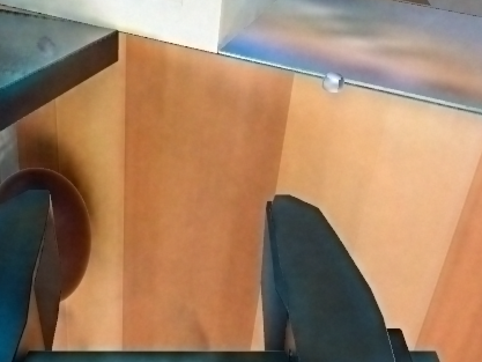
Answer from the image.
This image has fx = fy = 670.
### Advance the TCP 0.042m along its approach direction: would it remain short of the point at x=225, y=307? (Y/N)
Y

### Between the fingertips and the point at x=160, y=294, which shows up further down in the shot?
the point at x=160, y=294

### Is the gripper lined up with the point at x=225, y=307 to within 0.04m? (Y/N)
N

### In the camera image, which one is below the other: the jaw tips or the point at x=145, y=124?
the jaw tips

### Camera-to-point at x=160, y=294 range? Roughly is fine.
approximately 0.28m

